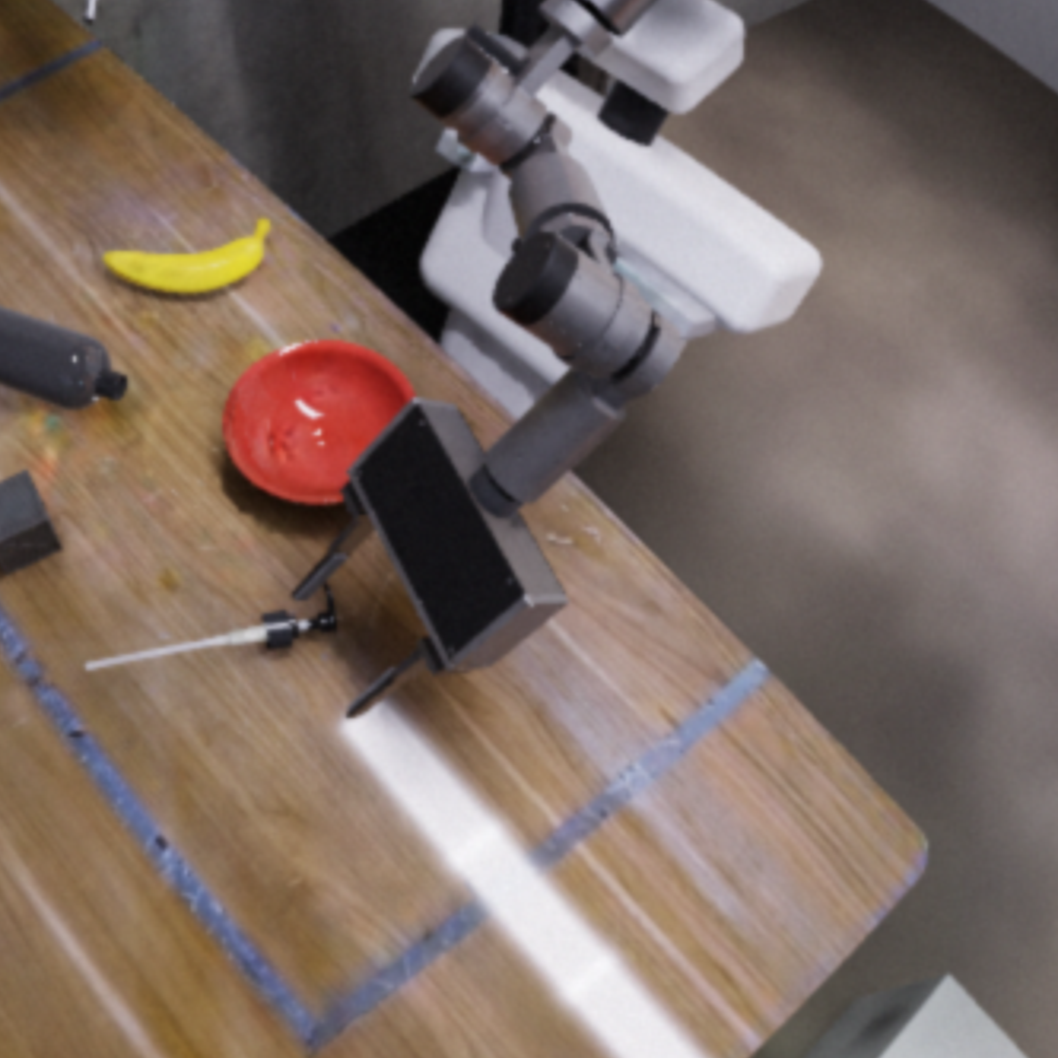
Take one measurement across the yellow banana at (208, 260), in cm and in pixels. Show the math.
True span ≈ 14.0 cm
Endpoints: (122, 279), (263, 249)
Span in pixels = √((263 − 122)² + (279 − 249)²) = 144 px
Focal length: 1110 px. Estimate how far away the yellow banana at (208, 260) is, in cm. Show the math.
Distance from the camera = focal length × true span ÷ span in pixels = 1110 × 14.0 ÷ 144 = 107.9 cm
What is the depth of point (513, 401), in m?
1.386
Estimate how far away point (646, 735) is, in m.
0.845
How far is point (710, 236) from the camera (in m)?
1.086
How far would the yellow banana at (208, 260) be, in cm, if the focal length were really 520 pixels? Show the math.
Distance from the camera = focal length × true span ÷ span in pixels = 520 × 14.0 ÷ 144 = 50.6 cm
